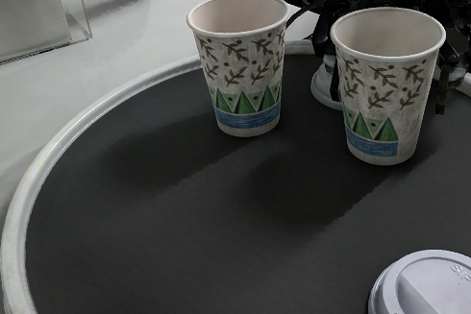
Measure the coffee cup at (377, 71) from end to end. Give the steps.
True span ≈ 13.1 cm
Endpoints: (354, 155), (395, 7)
Span in pixels = √((395 − 354)² + (155 − 7)²) = 154 px
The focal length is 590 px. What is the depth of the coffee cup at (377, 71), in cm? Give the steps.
Distance = focal length × true span ÷ span in pixels = 590 × 13.1 ÷ 154 = 50.2 cm
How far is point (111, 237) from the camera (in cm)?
45.2
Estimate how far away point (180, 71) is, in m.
0.648
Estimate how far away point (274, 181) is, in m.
0.494
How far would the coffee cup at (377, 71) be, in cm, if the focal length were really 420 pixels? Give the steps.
Distance = focal length × true span ÷ span in pixels = 420 × 13.1 ÷ 154 = 35.7 cm
